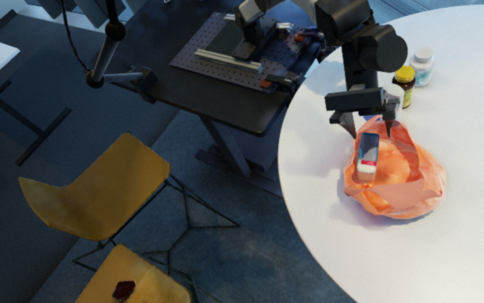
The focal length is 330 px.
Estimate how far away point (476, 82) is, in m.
0.807
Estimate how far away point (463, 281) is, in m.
0.600
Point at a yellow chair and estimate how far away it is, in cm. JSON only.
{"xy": [113, 267], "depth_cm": 123.8}
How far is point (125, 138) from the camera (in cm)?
159.7
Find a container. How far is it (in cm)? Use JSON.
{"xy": [367, 173], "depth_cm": 70.7}
